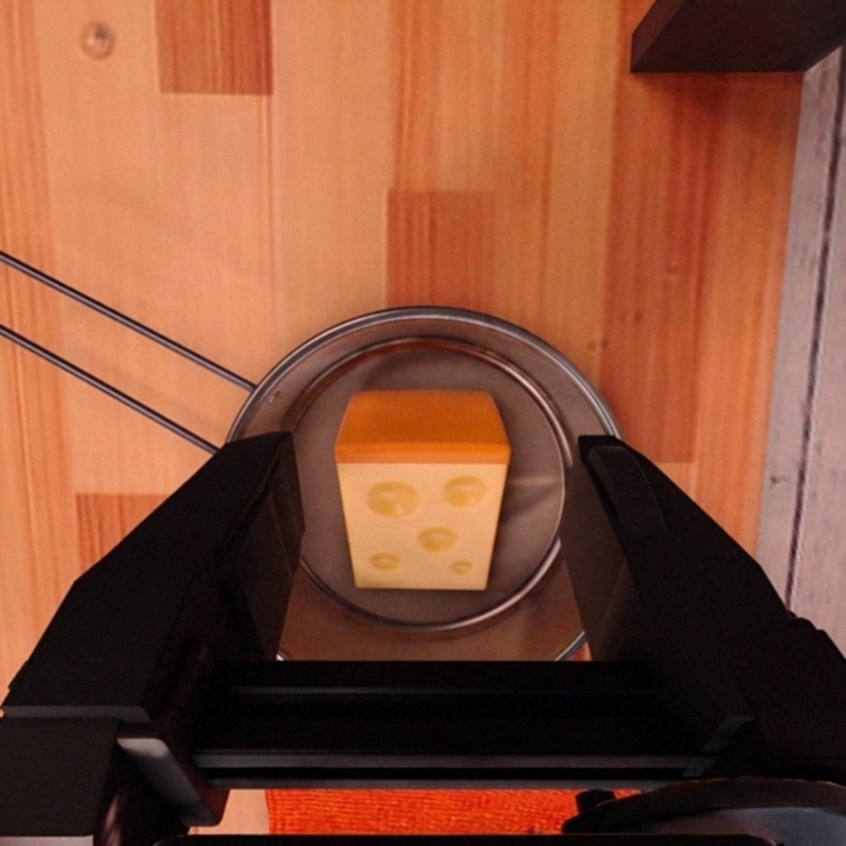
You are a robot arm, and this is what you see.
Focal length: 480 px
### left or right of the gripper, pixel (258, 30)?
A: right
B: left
B

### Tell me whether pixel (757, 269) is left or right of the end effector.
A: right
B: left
A

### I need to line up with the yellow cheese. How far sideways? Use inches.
Left by 0.1 inches.

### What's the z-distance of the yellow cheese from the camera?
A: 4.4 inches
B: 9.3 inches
A

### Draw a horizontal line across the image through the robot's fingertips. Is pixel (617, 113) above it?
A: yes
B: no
A

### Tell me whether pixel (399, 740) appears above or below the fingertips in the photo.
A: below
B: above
A

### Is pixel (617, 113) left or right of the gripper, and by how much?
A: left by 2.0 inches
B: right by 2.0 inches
B

